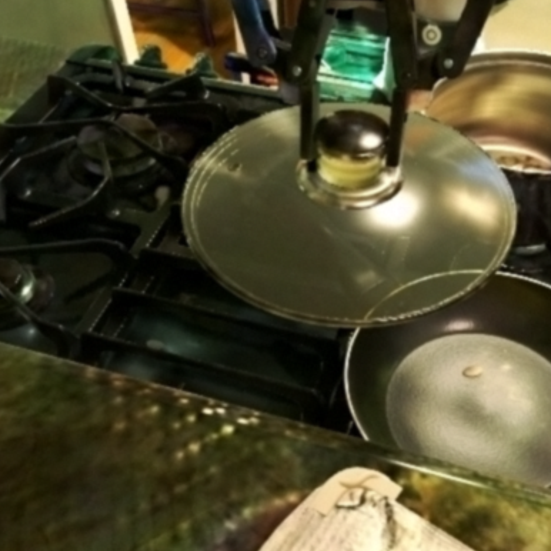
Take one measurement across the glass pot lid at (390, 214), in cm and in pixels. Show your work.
Physical size: about 18.8 cm
Endpoints: (181, 214), (516, 214)
Apparent size = 516 - 181 = 335 px
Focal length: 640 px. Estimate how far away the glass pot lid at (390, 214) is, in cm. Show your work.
Depth = focal length * physical size / apparent size = 640 * 18.8 / 335 = 35.9 cm
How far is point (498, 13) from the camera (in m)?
1.236
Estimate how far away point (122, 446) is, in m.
0.321
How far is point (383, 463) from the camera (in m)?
0.315
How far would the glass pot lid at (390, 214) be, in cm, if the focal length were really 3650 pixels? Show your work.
Depth = focal length * physical size / apparent size = 3650 * 18.8 / 335 = 204.8 cm
